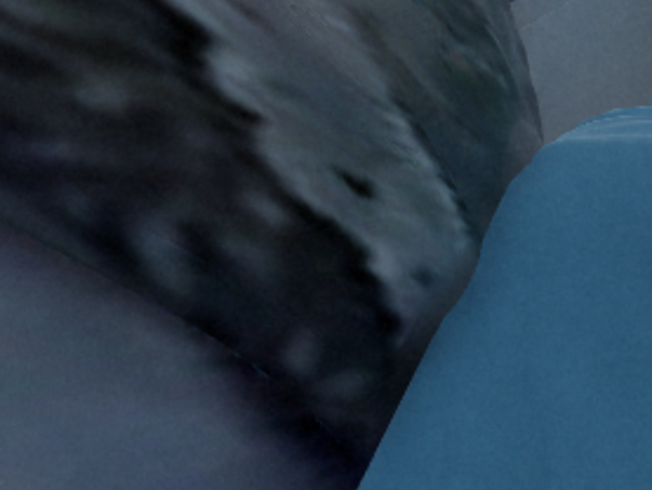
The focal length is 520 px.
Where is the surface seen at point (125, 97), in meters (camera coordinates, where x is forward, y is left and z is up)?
(0.067, 0.020, 0.016)

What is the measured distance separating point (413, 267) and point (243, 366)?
32 mm

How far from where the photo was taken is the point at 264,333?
8.0cm

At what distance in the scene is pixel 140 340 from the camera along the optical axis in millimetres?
72

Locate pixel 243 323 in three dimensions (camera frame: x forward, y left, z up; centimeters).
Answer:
(7.9, 0.9, -1.1)

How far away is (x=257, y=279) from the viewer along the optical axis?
0.07 m

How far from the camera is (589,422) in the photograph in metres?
0.06

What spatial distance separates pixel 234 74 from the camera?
7.8 centimetres

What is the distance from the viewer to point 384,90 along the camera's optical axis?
0.11 m

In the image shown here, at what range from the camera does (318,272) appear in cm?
7.9

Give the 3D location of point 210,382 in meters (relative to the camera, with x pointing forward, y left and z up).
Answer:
(0.077, 0.013, -0.019)

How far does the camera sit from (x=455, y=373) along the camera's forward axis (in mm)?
78

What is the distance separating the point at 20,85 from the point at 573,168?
0.13m

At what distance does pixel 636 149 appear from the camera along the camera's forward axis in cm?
15.3

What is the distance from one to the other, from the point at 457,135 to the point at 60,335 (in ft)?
0.32
